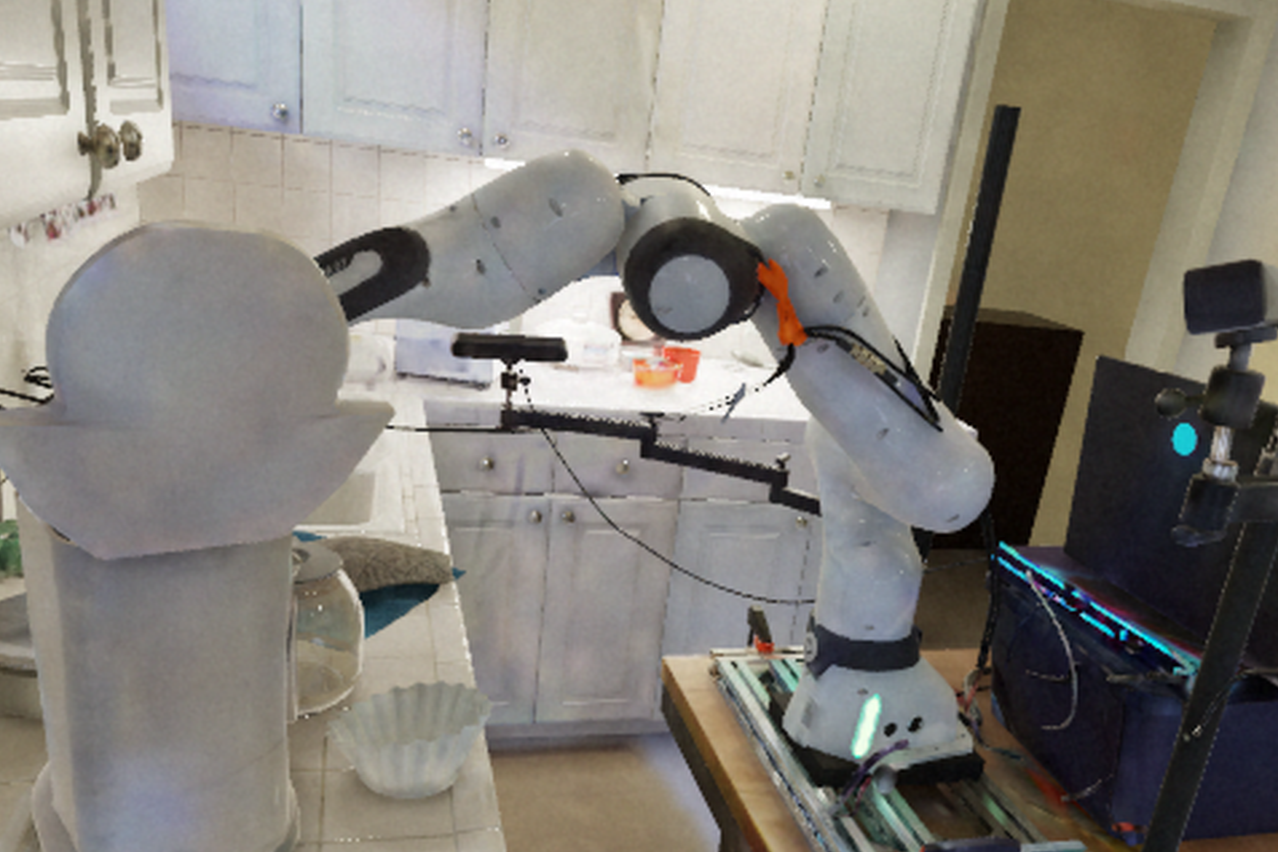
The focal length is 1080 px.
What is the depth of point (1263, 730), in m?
1.19
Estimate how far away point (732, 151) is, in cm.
257.7
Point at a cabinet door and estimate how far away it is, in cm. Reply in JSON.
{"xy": [727, 140], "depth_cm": 256.1}
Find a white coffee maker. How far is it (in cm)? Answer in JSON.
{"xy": [186, 371], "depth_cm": 57.9}
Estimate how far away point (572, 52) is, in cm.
239.3
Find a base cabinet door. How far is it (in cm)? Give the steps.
Pixel: (598, 566)
Edges: (544, 605), (663, 615)
Size in pixels = sqrt((663 - 544)**2 + (615 - 605)**2) = 119 px
Actual size ~ 30.1 cm
Depth = focal length * actual size / size in pixels = 1080 * 30.1 / 119 = 273.2 cm
